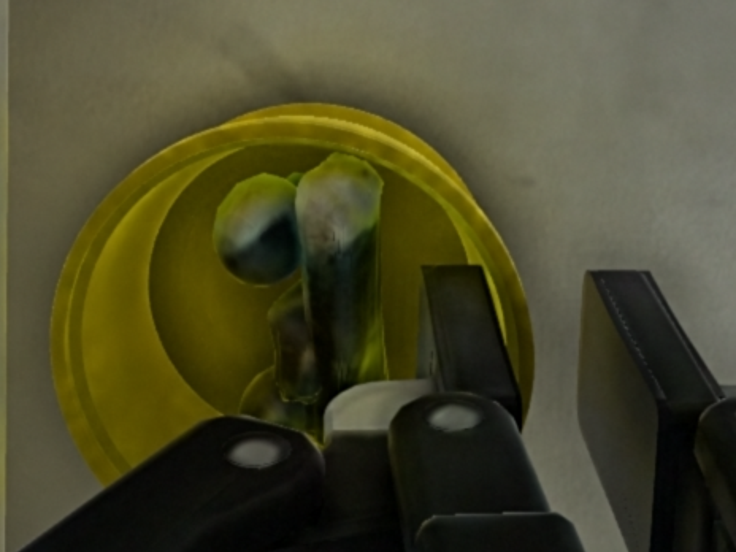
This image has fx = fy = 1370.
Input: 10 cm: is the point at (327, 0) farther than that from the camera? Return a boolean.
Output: true
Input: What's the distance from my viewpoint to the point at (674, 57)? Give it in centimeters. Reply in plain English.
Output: The z-distance from the camera to the point at (674, 57) is 19.0 cm.
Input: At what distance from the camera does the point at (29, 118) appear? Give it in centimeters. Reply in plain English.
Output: The distance between the lens and the point at (29, 118) is 19.8 cm.
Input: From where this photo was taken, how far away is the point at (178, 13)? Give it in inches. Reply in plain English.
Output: The point at (178, 13) lies at roughly 7.6 in from the camera.
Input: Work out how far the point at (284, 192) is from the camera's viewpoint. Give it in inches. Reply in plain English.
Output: The distance between the lens and the point at (284, 192) is 6.7 in.
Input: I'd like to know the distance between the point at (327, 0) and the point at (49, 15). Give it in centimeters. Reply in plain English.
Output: The estimated distance from the point at (49, 15) to the point at (327, 0) is 4.0 cm.
